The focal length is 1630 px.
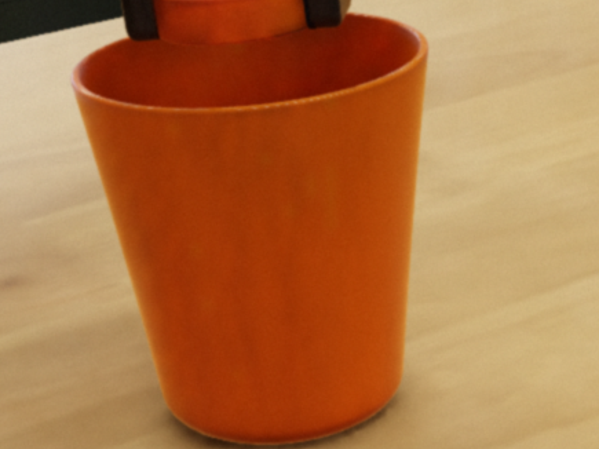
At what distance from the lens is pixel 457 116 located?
577 mm

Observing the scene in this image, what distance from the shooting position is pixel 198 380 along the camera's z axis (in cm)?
36.1

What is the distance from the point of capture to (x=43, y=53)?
71.0 centimetres

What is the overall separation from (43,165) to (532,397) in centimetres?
24.5

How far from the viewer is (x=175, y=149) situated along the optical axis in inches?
13.02

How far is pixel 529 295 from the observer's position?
1.409 ft

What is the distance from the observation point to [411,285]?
1.451 ft

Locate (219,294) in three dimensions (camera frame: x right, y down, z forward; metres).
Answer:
(-0.017, 0.015, 0.346)

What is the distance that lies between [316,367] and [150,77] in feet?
0.27

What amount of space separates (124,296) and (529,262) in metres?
0.11

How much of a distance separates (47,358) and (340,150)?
124 millimetres

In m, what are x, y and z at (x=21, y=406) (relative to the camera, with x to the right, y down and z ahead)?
(-0.067, 0.044, 0.395)

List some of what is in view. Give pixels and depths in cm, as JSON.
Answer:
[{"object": "orange cup", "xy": [310, 142], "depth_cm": 32.9}, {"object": "orange disc", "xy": [192, 8], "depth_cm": 34.0}]

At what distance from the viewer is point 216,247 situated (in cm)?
34.0

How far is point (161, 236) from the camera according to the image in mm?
345
